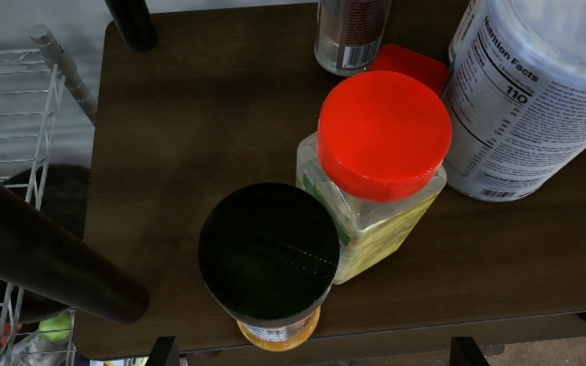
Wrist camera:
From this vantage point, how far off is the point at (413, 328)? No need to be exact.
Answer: About 29 cm.
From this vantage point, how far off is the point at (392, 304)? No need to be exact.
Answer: About 29 cm.
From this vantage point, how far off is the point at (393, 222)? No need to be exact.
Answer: About 21 cm.
